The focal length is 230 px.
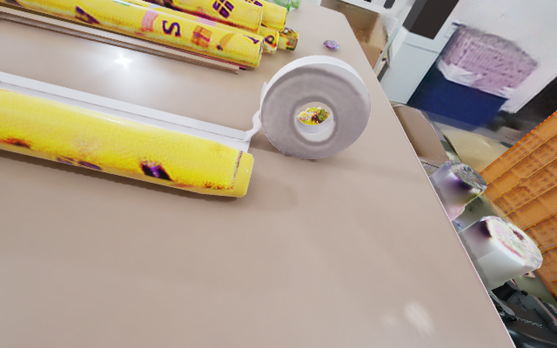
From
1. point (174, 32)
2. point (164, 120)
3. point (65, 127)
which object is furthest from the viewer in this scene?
point (174, 32)

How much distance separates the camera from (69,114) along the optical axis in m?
0.11

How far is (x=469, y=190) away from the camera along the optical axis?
291 mm

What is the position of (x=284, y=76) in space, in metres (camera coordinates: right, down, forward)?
(0.003, -0.055, 0.129)

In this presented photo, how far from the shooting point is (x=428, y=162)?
0.43m

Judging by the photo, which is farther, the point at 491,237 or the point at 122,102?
the point at 491,237

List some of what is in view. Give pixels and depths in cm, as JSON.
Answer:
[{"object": "white strip", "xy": [190, 122], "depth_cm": 16.5}, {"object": "white tape roll", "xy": [328, 141], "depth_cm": 16.0}, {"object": "yellow paper roll", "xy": [182, 145], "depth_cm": 11.5}, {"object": "brown strip", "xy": [35, 17], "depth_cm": 21.0}]

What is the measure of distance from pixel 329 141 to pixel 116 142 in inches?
4.90

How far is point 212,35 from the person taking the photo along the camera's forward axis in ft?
0.77

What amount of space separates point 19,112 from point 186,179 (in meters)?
0.08

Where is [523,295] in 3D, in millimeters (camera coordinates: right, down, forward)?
(259, 128, 241)

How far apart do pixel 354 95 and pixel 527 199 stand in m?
0.69

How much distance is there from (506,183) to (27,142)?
2.832ft

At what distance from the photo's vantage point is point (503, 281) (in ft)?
0.79

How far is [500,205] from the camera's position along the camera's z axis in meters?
0.59

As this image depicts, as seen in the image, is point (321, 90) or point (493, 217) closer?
point (321, 90)

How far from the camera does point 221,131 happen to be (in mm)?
166

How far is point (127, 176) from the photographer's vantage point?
0.12 m
